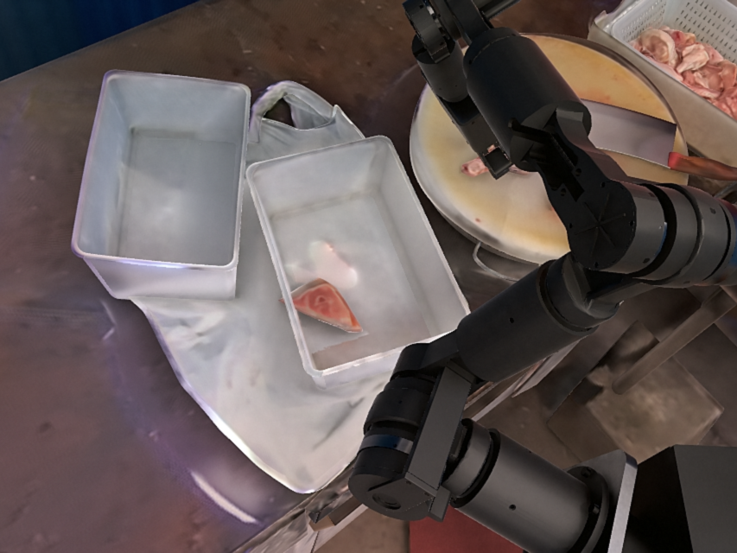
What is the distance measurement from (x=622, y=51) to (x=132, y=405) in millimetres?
937

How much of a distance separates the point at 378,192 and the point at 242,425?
433 millimetres

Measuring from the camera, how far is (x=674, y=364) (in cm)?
186.9

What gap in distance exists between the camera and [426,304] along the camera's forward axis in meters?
1.111

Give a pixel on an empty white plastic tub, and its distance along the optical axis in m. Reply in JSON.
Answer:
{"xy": [185, 176], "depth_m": 1.166}

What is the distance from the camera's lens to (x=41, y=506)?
36.48 inches

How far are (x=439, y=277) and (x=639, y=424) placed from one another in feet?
3.241

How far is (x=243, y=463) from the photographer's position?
982mm

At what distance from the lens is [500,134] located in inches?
24.64

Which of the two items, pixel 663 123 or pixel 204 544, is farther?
pixel 663 123

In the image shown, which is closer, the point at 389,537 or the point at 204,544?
the point at 204,544

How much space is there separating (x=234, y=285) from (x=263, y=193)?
0.150m

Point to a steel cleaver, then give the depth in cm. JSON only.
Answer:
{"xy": [647, 137], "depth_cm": 117.0}

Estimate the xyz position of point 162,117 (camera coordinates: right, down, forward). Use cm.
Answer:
(-31.5, -24.4, 117.7)

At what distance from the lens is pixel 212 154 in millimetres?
1191

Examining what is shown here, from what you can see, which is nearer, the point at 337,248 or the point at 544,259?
the point at 544,259

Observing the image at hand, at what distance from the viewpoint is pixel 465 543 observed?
1.765 metres

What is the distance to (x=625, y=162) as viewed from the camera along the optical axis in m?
1.157

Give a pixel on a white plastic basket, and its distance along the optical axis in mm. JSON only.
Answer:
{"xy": [722, 6], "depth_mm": 1385}

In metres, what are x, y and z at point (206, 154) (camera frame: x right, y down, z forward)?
(-0.251, -0.189, 1.190)
